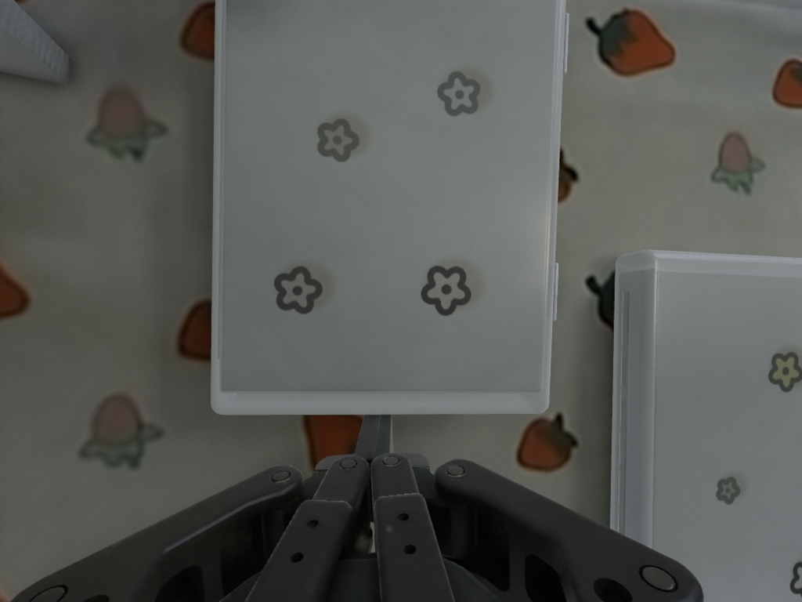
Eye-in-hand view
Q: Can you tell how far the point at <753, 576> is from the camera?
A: 7.0 in
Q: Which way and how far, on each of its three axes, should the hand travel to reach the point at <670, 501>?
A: 5.2 in to the right; 1.5 in down; 0.5 in forward
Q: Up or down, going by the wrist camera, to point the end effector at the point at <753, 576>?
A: Down
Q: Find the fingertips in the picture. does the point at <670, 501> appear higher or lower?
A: Lower
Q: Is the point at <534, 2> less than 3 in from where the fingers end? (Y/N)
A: N
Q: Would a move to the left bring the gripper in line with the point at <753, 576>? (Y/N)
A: N
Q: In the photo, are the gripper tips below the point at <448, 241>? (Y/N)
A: Y
